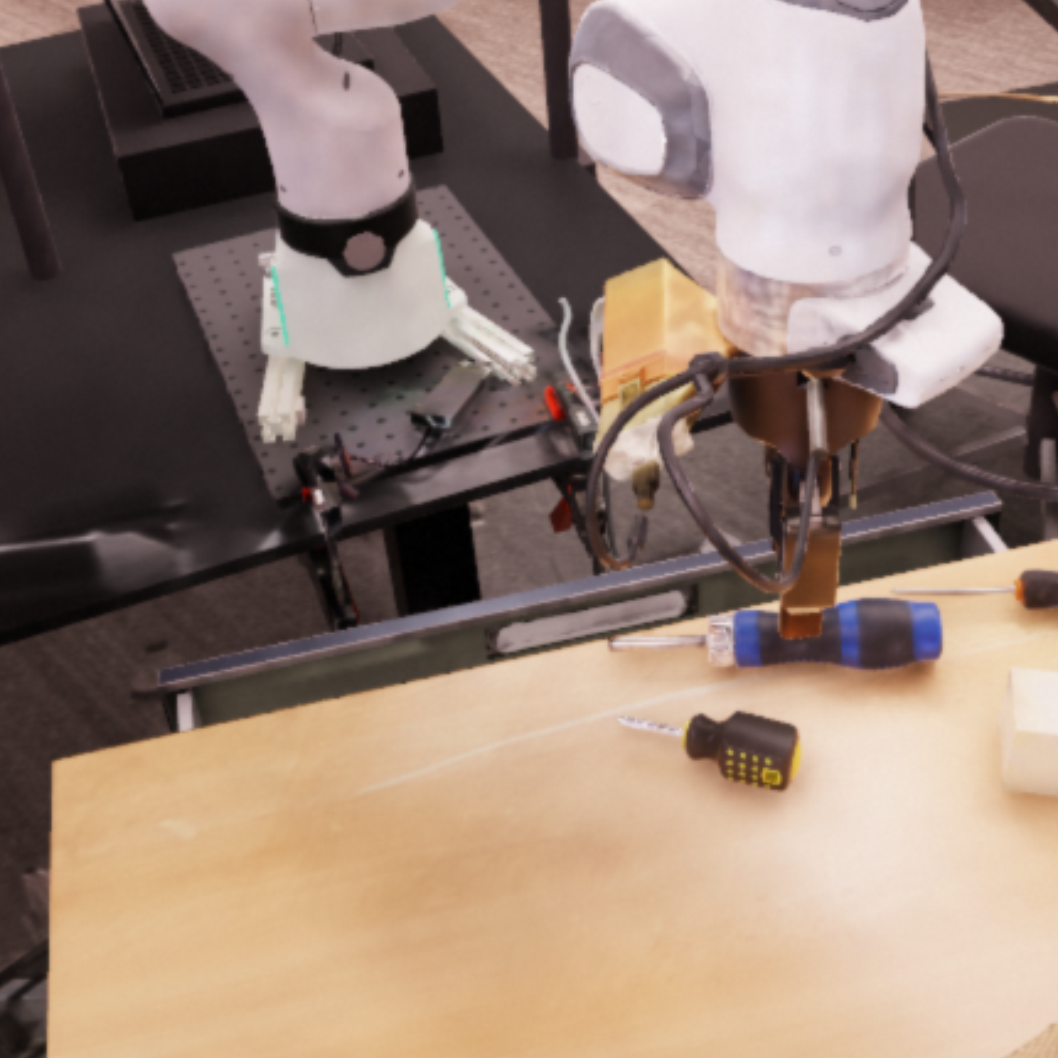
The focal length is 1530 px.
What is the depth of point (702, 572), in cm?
113.7
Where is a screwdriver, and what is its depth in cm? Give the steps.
Location: (727, 744)
Edge pixels: (617, 716), (799, 761)
Span in the image = √((799 - 617)² + (761 - 716)²) = 187 px
Actual span ≈ 9.9 cm
Depth = focal length × actual span / span in the image = 1530 × 9.9 / 187 = 81.0 cm
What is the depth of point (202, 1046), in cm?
70.5
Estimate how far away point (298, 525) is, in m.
1.227
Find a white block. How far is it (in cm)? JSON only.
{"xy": [1046, 717], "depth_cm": 75.7}
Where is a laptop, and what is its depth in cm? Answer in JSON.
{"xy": [190, 89], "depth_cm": 170.1}
